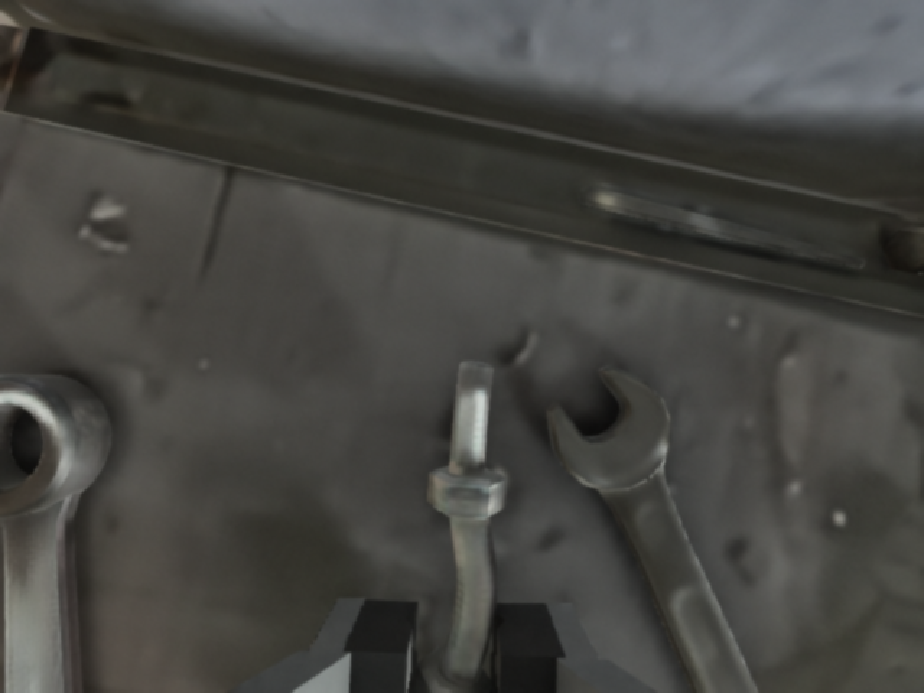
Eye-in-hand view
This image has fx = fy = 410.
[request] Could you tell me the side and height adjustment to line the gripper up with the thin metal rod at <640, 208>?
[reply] Needs 5.4 centimetres to the right and 9.8 centimetres up to point at the thin metal rod.
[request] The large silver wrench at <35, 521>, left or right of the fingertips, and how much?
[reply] Close to 9.6 centimetres to the left.
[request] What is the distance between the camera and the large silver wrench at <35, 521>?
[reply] Somewhere near 9.4 centimetres.
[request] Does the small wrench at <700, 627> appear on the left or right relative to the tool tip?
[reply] Easy: right.
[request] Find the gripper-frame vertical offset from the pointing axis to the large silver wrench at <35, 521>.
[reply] Approximately 1.6 centimetres up.
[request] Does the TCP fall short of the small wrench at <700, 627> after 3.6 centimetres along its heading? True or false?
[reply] false
